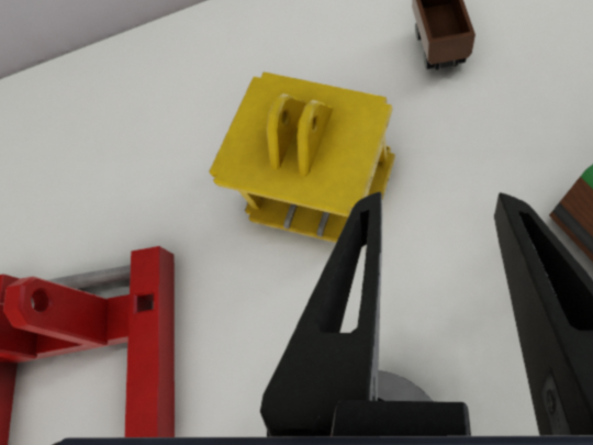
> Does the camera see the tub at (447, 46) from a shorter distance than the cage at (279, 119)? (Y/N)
N
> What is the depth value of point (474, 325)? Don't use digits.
one hundred ninety millimetres
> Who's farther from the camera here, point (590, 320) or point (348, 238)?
point (348, 238)
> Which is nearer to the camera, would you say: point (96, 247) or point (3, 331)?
point (3, 331)
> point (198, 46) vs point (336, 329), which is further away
point (198, 46)
